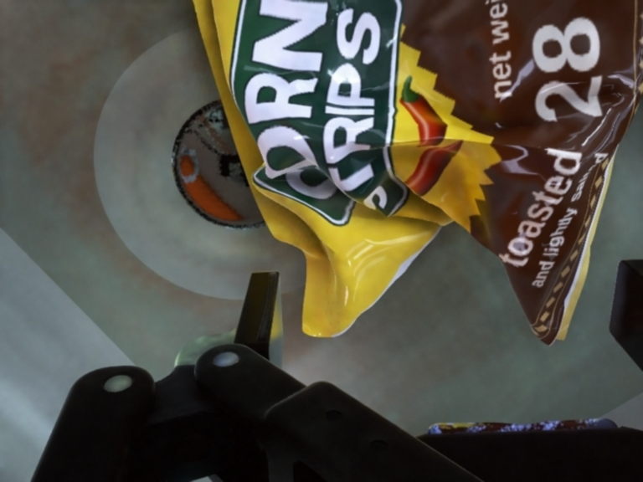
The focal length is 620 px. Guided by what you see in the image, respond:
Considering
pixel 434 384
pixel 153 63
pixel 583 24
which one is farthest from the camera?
pixel 434 384

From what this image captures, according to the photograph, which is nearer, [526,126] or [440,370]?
[526,126]

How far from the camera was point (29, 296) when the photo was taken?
20.8 centimetres

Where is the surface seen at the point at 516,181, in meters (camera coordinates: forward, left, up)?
(0.139, -0.043, 0.013)

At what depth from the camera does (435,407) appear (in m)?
0.240

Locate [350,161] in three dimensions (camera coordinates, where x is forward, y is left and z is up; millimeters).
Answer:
(145, -7, 18)

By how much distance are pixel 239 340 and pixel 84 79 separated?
0.353 ft

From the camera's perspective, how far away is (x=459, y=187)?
0.156 m

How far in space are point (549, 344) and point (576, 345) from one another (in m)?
0.065

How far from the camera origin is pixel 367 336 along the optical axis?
0.744 ft

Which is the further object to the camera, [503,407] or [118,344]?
[503,407]

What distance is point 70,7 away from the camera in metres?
0.180

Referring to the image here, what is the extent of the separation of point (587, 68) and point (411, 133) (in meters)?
0.039

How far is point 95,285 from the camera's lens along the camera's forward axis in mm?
211

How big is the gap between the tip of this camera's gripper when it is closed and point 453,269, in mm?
50

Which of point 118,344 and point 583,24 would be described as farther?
point 118,344

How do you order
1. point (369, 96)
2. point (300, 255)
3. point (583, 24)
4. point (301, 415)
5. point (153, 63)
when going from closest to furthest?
point (301, 415), point (583, 24), point (369, 96), point (153, 63), point (300, 255)

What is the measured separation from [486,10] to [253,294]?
82 millimetres

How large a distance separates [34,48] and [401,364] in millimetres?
161

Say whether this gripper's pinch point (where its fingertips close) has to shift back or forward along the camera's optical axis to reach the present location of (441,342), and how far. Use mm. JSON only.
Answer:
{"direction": "forward", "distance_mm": 58}

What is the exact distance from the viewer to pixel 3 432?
0.202 m

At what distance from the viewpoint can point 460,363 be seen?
23.3 centimetres

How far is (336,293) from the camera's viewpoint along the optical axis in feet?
0.556

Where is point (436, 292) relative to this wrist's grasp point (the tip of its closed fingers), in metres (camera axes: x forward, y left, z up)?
(0.051, -0.008, -0.008)

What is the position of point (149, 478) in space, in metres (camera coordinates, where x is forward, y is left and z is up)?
(0.110, 0.030, -0.042)

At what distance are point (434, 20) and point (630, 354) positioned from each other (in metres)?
0.093

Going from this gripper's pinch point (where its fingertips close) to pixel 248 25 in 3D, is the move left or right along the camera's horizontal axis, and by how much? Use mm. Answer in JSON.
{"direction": "left", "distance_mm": 50}
